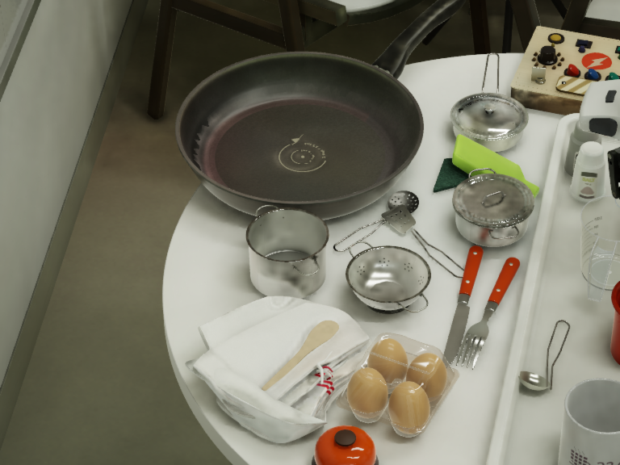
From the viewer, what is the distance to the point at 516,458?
2.076 m

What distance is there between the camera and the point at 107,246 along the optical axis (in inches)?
135.85

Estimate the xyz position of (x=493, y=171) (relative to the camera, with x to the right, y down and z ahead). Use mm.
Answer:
(227, -75, 2394)

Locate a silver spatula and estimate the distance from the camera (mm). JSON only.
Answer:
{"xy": [383, 215], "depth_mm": 2377}

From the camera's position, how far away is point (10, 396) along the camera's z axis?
10.251 ft

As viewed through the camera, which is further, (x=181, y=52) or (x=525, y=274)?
(x=181, y=52)

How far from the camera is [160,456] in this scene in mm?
3068

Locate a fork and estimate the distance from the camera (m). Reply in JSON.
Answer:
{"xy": [508, 266], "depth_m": 2.299}

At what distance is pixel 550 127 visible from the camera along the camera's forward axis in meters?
2.519

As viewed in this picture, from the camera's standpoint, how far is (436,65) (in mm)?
2625

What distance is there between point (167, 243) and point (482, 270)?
1234 mm

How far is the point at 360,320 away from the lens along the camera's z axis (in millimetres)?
2249

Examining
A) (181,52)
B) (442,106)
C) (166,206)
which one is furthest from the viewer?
(181,52)

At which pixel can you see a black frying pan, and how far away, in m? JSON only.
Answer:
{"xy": [266, 146], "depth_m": 2.486}

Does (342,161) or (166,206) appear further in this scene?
(166,206)

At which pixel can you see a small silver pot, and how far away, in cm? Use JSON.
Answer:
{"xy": [290, 264], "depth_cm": 223.5}

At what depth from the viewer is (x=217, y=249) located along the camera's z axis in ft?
7.695

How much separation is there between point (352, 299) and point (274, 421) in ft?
0.803

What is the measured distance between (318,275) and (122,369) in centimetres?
101.5

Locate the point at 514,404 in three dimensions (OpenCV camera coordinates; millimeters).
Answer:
(225, 188, 2126)

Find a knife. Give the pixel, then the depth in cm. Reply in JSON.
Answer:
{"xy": [466, 289], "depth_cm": 227.1}

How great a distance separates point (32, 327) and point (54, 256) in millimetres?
170

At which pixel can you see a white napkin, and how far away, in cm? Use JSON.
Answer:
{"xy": [264, 343], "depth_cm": 218.0}
